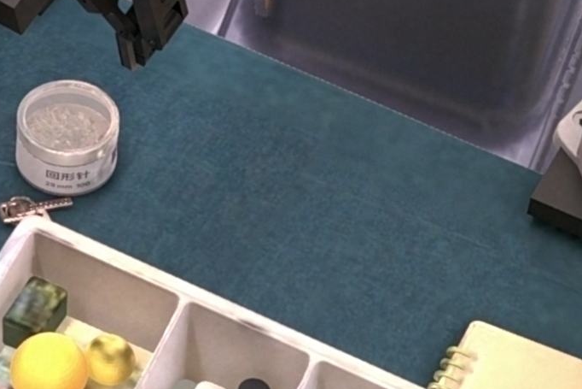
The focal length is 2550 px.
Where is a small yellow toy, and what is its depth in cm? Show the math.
Pixel: (103, 352)
Opposite edges: (105, 334), (115, 384)
Apparent size = √((115 - 105)² + (384 - 334)²) = 51 px
Real size ≈ 2.3 cm
Depth = focal length × real size / apparent size = 2550 × 2.3 / 51 = 115.0 cm
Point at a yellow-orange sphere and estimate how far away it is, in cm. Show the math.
Pixel: (40, 377)
Opposite edges: (10, 371), (87, 371)
Apparent size = 87 - 10 = 77 px
Real size ≈ 3.4 cm
Depth = focal length × real size / apparent size = 2550 × 3.4 / 77 = 112.6 cm
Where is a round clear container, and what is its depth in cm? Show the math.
Pixel: (81, 182)
Opposite edges: (17, 163), (114, 169)
Apparent size = √((114 - 17)² + (169 - 163)²) = 97 px
Real size ≈ 5.7 cm
Depth = focal length × real size / apparent size = 2550 × 5.7 / 97 = 149.8 cm
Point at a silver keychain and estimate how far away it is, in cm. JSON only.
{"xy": [18, 215], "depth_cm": 147.4}
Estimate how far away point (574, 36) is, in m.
1.75
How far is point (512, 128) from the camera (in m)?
1.75
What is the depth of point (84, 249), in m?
1.15
